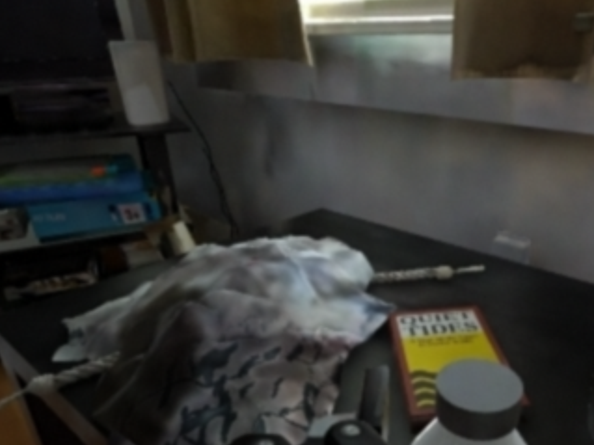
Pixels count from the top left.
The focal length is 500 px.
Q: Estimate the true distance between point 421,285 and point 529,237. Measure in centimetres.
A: Around 38 centimeters.
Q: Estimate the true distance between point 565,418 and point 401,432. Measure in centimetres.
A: Around 15 centimeters.
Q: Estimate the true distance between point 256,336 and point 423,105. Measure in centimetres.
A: Around 67 centimeters.
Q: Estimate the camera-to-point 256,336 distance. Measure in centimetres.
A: The camera is 48 centimeters from point 256,336.
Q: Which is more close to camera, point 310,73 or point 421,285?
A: Point 421,285 is closest.
